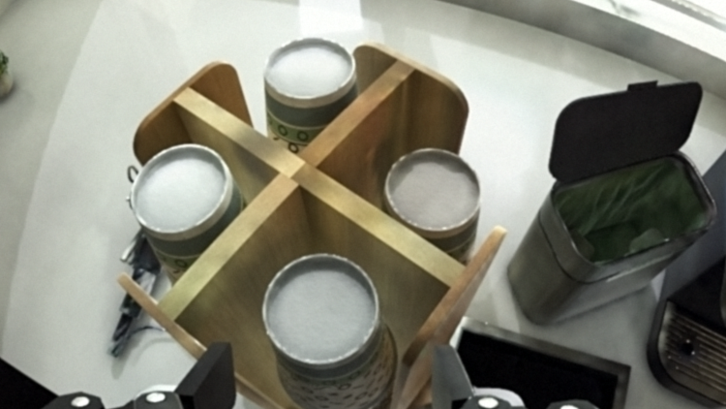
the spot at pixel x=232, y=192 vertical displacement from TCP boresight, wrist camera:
Up: 0.05 m
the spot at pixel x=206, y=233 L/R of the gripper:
Left
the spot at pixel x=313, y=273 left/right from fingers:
Left: 0.02 m
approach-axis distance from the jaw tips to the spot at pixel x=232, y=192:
0.13 m
